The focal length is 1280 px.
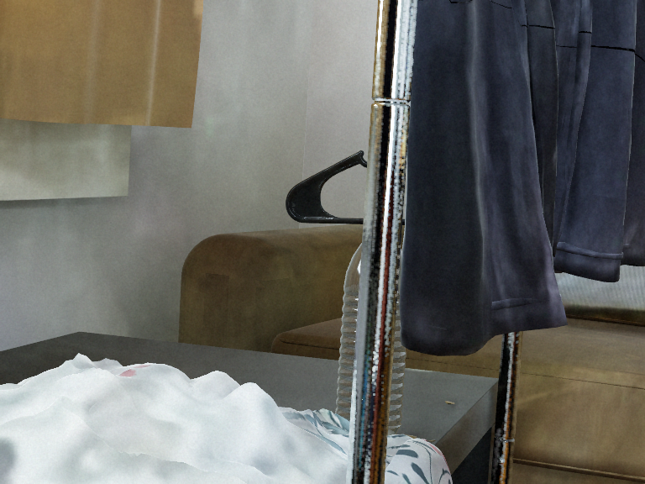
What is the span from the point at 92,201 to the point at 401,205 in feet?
4.387

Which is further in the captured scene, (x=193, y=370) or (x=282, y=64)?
(x=282, y=64)

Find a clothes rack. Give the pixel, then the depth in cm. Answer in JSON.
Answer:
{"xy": [360, 455], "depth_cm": 77.4}

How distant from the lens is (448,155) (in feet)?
2.618

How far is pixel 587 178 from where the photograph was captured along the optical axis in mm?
1022

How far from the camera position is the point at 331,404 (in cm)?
130.0

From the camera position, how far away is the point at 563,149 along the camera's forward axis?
3.301 ft

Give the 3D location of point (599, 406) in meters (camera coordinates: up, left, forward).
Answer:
(-0.204, -0.345, 1.591)

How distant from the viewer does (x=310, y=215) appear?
140.8cm

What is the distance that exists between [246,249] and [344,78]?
103.7 cm

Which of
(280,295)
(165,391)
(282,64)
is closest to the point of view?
(165,391)

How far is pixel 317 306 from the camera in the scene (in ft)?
6.566

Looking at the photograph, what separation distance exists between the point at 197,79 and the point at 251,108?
25.7 cm

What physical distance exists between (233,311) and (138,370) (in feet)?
3.010

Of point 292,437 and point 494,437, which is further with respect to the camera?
point 494,437

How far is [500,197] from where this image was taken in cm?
87.2

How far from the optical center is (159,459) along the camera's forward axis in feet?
2.816

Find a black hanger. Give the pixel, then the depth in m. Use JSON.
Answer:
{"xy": [306, 206], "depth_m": 1.408}

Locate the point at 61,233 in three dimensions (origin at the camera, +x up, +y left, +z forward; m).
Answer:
(0.014, 0.400, 1.960)
